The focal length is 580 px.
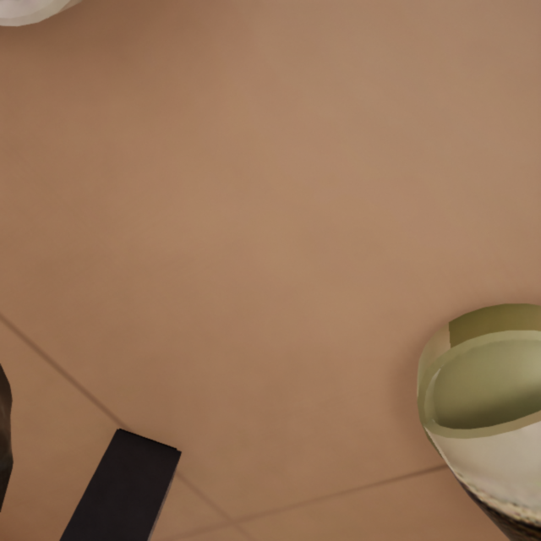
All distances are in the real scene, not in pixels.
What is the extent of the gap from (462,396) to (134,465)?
192mm

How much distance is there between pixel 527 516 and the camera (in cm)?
25.0

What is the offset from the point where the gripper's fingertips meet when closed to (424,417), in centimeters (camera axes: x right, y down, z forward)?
(7.0, 4.9, 16.6)

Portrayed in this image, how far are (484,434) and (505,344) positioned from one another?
0.039 metres

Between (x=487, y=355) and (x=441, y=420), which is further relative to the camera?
(x=441, y=420)

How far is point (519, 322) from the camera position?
0.768 feet

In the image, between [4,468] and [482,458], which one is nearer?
[4,468]

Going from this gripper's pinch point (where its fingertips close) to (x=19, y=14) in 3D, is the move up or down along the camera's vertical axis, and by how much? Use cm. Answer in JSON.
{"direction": "up", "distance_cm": 10.4}

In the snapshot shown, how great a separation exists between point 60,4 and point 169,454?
0.839 ft

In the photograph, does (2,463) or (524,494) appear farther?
(524,494)

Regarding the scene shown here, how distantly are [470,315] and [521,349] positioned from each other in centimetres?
2.4

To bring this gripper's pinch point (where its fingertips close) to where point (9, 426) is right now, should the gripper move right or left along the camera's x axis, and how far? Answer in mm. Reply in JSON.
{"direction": "left", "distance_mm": 47}

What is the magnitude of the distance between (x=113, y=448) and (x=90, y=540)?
55 mm

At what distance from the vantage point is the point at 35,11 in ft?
0.632

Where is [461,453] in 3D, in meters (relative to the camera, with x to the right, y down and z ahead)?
(0.083, 0.080, 0.255)

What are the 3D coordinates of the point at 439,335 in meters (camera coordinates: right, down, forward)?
(0.075, 0.028, 0.256)

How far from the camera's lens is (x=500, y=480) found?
24.9 cm

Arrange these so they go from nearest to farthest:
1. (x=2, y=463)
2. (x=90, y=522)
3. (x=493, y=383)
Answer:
(x=2, y=463), (x=493, y=383), (x=90, y=522)

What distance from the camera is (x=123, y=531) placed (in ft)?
1.019

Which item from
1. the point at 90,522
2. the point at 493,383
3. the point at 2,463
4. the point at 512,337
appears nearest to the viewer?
the point at 2,463

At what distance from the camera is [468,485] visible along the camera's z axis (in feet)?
0.872

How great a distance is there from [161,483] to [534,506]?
0.650 ft

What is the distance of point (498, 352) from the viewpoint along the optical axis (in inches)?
9.65

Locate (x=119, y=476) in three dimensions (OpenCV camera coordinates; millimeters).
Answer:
(-86, 118, 333)

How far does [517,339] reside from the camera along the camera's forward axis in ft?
0.785

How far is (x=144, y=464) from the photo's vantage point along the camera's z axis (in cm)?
34.3

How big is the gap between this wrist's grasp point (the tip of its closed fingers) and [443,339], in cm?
16.9
